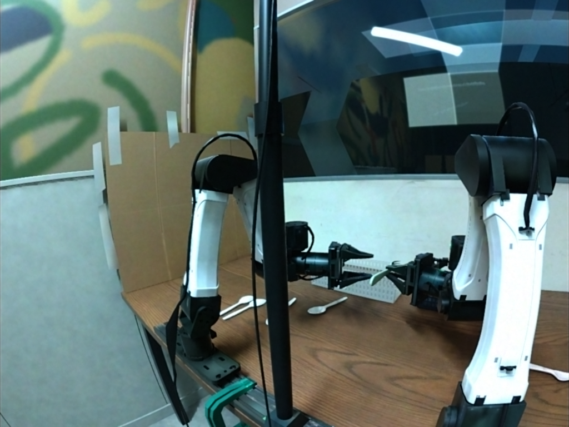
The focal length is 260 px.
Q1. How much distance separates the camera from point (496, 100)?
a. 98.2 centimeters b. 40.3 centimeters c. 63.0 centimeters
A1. c.

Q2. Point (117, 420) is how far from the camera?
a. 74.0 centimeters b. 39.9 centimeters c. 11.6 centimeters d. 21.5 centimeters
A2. a.

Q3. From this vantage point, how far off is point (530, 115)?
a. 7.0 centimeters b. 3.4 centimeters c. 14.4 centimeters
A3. c.

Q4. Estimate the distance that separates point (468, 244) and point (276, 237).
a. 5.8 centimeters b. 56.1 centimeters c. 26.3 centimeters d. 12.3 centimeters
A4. c.

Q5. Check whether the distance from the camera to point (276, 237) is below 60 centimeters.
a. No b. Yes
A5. b.

